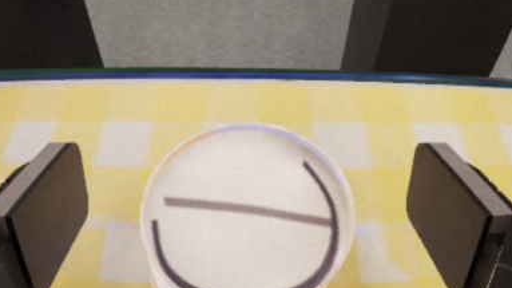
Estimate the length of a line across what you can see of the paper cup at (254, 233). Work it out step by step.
Real span ≈ 5.4 cm
Edges: (140, 210), (348, 252)
Span in pixels = sqrt((348 - 140)^2 + (252 - 210)^2) = 212 px
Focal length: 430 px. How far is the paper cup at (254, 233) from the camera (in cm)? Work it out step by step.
Depth = focal length * real span / span in pixels = 430 * 5.4 / 212 = 11.0 cm
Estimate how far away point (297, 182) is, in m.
0.11
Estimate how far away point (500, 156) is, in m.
0.20
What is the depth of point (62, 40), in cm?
48.7
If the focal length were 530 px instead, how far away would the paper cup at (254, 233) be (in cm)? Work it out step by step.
Depth = focal length * real span / span in pixels = 530 * 5.4 / 212 = 13.5 cm
